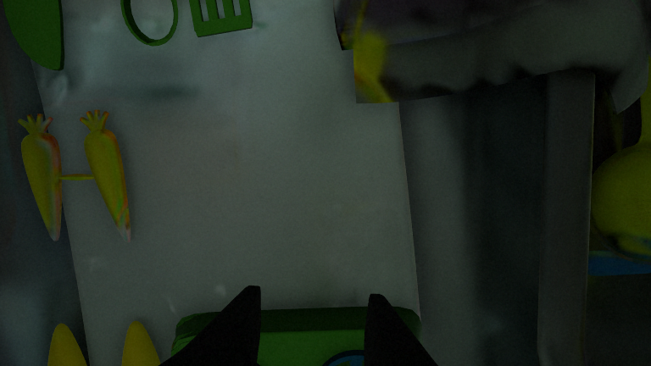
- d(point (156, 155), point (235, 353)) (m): 0.110
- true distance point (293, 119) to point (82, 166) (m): 0.079
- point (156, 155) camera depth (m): 0.177
